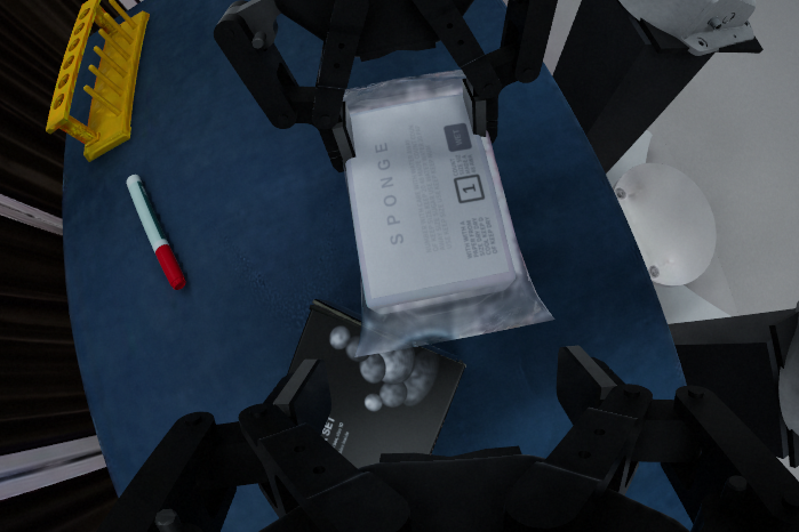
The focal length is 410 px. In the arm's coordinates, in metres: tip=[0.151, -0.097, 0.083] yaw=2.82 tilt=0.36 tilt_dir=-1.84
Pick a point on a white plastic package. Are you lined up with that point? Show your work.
White plastic package: pixel (402, 178)
Where the gripper would land: (443, 361)
Gap right in the image ≈ -0.015 m
Gap up in the image ≈ 0.088 m
Image right, in the arm's axes = (cos(yaw), sin(yaw)) = (cos(2.82), sin(2.82)) = (-0.949, 0.316)
Image up, in the arm's axes = (-sin(yaw), cos(yaw)) = (-0.316, -0.949)
Move = gap right * image right + gap up * image up = -0.015 * (-0.949, 0.316) + 0.088 * (-0.316, -0.949) = (-0.014, -0.088) m
Target = tip + move = (0.151, -0.097) + (-0.014, -0.088) = (0.137, -0.185) m
Length of the move = sqrt((-0.014)^2 + (-0.088)^2) = 0.089 m
Lined up (within 0.02 m)? 0.089 >= 0.02, so no
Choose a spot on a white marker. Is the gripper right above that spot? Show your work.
White marker: pixel (156, 233)
Where the gripper would land: (443, 361)
Gap right in the image ≈ -0.276 m
Gap up in the image ≈ 0.122 m
Image right, in the arm's axes = (cos(yaw), sin(yaw)) = (cos(2.82), sin(2.82)) = (-0.949, 0.316)
Image up, in the arm's axes = (-sin(yaw), cos(yaw)) = (-0.316, -0.949)
Move = gap right * image right + gap up * image up = -0.276 * (-0.949, 0.316) + 0.122 * (-0.316, -0.949) = (0.223, -0.203) m
Target = tip + move = (0.151, -0.097) + (0.223, -0.203) = (0.374, -0.300) m
Length of the move = sqrt(0.223^2 + (-0.203)^2) = 0.302 m
Lined up (within 0.02 m)? 0.302 >= 0.02, so no
